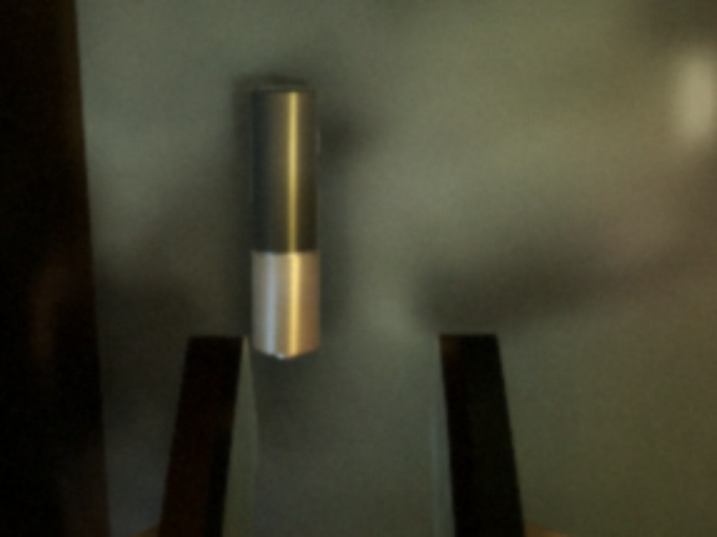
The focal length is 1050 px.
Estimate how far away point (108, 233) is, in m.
0.176
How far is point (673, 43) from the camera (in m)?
0.165
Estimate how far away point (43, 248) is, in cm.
16.9
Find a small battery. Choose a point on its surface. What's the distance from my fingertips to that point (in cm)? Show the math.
Where the fingertips would meet: at (343, 381), depth ~ 13.0 cm
Small battery: at (293, 295), depth ~ 16.6 cm
Ahead = object depth - fingertip depth = 16.6 - 13.0 = 3.6 cm
Right of the fingertips ~ -0.8 cm
Down from the fingertips ~ -0.6 cm
Total distance = sqrt(ahead**2 + right**2 + down**2) = sqrt(3.6**2 + (-0.8)**2 + (-0.6)**2) = 3.7 cm
